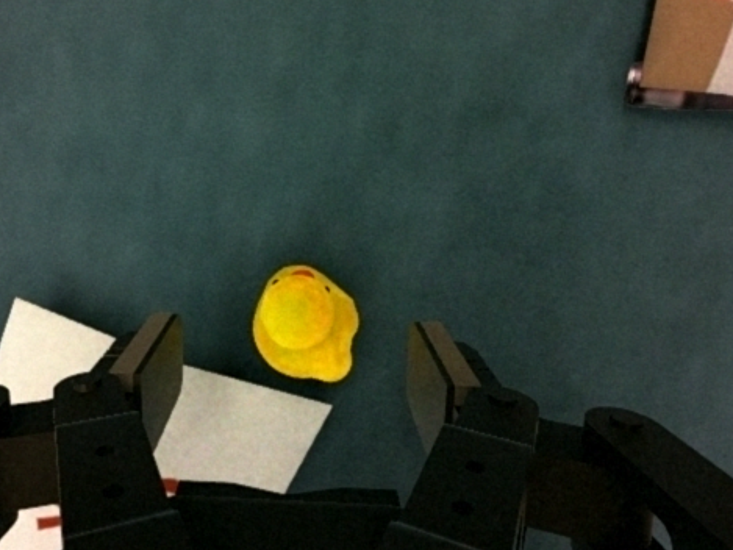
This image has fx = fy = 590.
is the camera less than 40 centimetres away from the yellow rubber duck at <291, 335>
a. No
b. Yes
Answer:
b
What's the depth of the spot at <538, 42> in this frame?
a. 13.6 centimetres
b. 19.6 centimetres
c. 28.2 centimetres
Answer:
b
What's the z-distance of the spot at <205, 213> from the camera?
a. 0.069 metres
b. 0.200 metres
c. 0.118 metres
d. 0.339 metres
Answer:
b
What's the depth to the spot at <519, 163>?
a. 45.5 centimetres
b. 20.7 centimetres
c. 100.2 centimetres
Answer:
b
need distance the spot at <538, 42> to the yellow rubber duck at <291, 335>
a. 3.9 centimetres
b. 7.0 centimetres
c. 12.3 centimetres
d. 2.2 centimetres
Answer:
c
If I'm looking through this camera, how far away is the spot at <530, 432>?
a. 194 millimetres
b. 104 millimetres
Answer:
b
